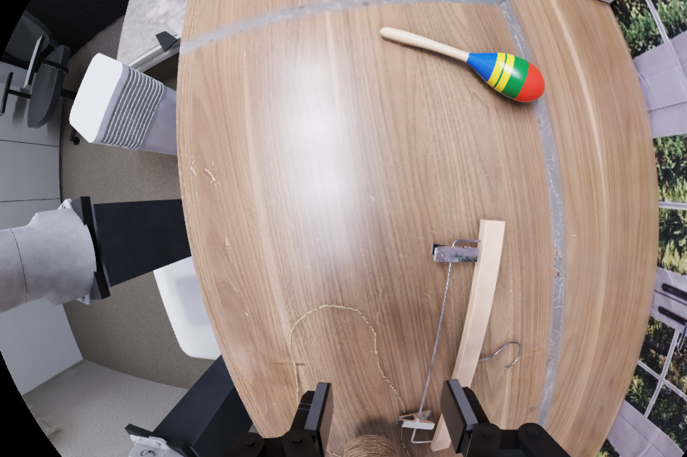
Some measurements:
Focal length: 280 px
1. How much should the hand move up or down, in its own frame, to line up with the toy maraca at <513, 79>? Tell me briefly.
You'd move 0.226 m up.
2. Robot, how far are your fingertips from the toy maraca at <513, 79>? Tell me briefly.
I'd put it at 0.295 m.
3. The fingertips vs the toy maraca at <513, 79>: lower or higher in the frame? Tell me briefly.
In the frame, the fingertips appear lower than the toy maraca at <513, 79>.
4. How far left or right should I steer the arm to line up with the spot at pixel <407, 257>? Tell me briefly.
Probably 0.030 m right.
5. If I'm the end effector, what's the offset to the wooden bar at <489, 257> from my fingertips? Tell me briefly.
I'd say 0.118 m right, 0.038 m up and 0.155 m forward.
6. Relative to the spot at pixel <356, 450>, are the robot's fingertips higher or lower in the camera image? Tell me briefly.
In the camera image, the robot's fingertips appear higher than the spot at pixel <356, 450>.
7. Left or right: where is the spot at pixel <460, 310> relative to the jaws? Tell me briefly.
Right!
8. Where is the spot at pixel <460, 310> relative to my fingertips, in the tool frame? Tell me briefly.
Go 0.095 m right, 0.030 m down and 0.174 m forward.
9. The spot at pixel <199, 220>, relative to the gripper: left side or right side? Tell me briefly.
My answer: left.
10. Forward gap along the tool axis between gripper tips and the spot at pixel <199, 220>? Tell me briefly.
Around 0.172 m forward.
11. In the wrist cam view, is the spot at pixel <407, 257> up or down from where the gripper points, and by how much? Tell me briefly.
Go 0.037 m up.
